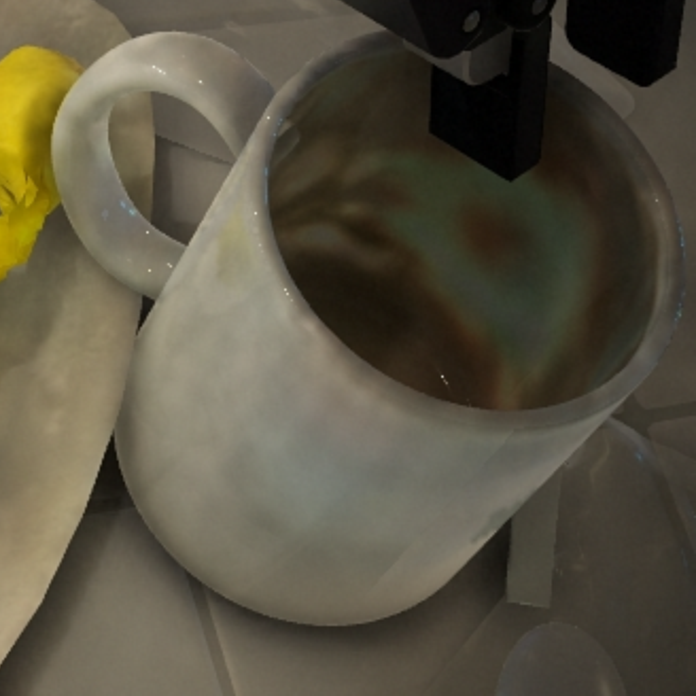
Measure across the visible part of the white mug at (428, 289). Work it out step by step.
Physical size ≈ 11.0 cm
Edges: (132, 356), (683, 232)
Size in pixels = √((683 - 132)² + (356 - 232)²) = 565 px
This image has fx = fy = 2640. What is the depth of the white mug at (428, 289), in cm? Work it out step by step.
Depth = focal length × physical size / size in pixels = 2640 × 11.0 / 565 = 51.4 cm
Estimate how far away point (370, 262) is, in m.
0.561
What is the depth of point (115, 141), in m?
0.571
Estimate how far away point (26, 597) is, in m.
0.512
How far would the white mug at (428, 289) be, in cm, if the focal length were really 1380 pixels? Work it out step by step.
Depth = focal length × physical size / size in pixels = 1380 × 11.0 / 565 = 26.9 cm
